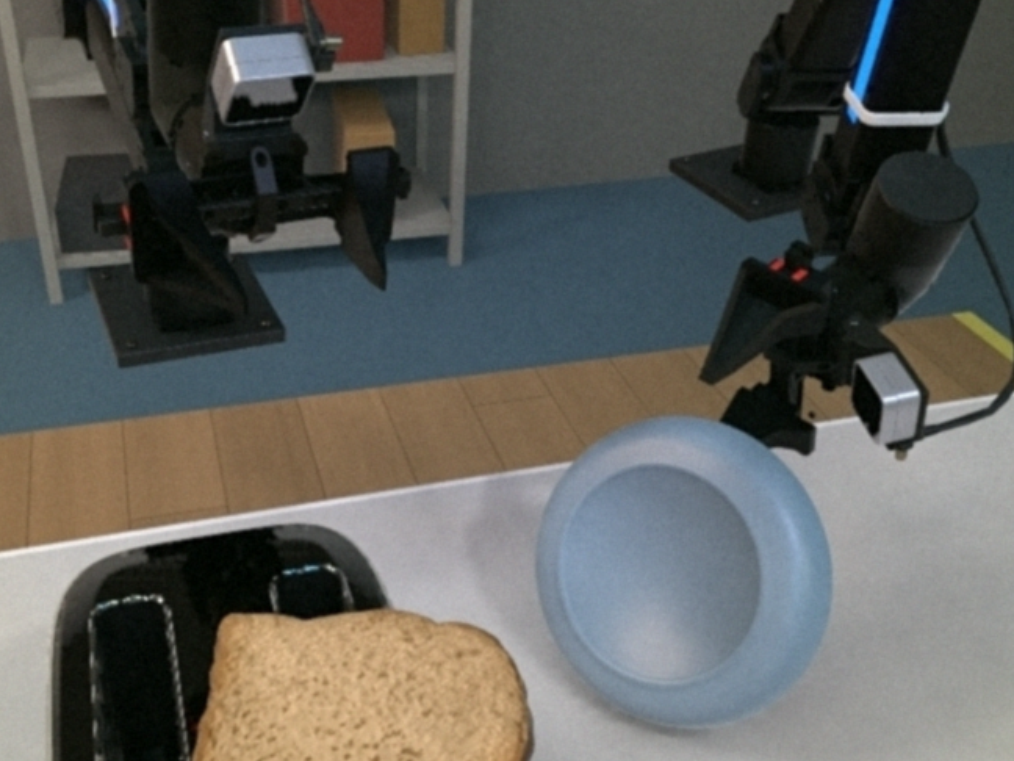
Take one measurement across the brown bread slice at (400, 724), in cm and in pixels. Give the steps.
Actual size ≈ 15.2 cm
Edges: (198, 731), (533, 720)
Size in the image = √((533 − 198)² + (731 − 720)²) = 335 px
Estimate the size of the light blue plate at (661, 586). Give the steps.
Actual size ≈ 20.2 cm
Edges: (683, 416), (683, 728)
Size in the image = 728 − 416 = 312 px
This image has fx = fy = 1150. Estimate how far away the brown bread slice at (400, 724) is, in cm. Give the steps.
Depth = focal length × actual size ÷ size in the image = 1150 × 15.2 ÷ 335 = 52.2 cm
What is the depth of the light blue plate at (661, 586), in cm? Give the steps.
Depth = focal length × actual size ÷ size in the image = 1150 × 20.2 ÷ 312 = 74.5 cm
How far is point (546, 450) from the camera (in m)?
2.31
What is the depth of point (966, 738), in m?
0.78
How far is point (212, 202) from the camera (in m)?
0.59
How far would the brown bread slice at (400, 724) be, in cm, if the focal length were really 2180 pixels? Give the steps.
Depth = focal length × actual size ÷ size in the image = 2180 × 15.2 ÷ 335 = 98.9 cm
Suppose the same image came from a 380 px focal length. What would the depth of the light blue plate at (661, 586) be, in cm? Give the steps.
Depth = focal length × actual size ÷ size in the image = 380 × 20.2 ÷ 312 = 24.6 cm
